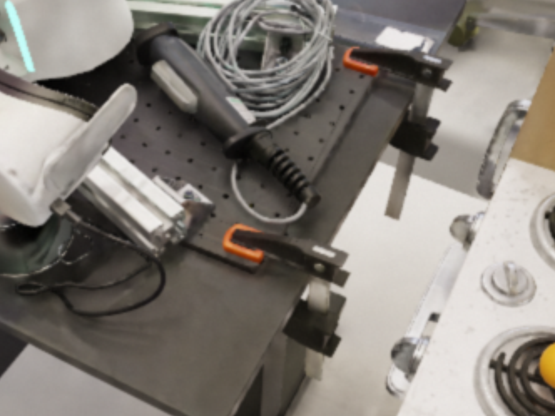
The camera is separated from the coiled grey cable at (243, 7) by 81.8 centimetres.
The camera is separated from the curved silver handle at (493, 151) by 104.3 centimetres.
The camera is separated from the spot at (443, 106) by 186.4 centimetres.
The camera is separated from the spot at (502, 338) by 80.7 centimetres.
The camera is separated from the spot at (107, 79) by 82.3 centimetres.
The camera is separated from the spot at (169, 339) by 63.7 centimetres.
